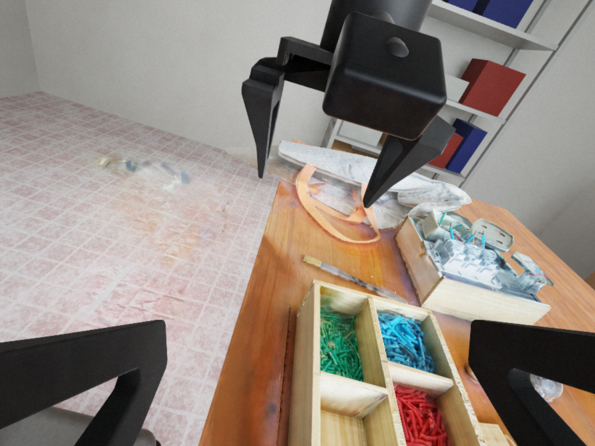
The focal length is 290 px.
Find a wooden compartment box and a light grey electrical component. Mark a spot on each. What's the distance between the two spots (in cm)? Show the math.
Wooden compartment box: at (354, 409), depth ≈ 23.7 cm
Light grey electrical component: at (449, 259), depth ≈ 39.3 cm
Difference across the image ≈ 19.4 cm
Depth difference = 39.3 - 23.7 = 15.6 cm
Total distance = √(difference across the image² + depth difference²) = √(19.4² + 15.6²) = 24.9 cm
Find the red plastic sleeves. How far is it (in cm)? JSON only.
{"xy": [425, 444], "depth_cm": 22.5}
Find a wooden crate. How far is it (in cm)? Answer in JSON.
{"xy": [461, 306], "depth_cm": 39.9}
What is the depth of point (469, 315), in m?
0.407
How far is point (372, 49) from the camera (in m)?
0.104
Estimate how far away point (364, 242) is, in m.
0.486
